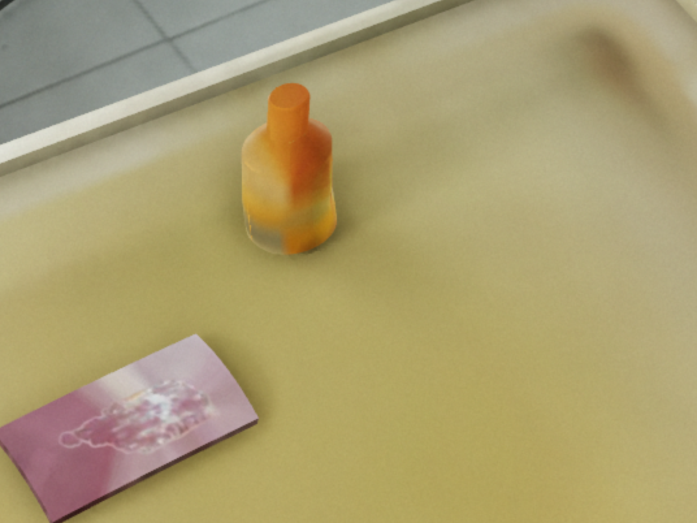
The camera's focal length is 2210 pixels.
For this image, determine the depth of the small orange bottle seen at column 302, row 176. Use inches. 23.9 inches.
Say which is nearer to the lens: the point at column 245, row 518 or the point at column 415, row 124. The point at column 245, row 518.
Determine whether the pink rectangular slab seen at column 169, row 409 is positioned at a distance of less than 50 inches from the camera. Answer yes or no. Yes.
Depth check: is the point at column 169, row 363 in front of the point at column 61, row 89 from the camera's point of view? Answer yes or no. Yes.
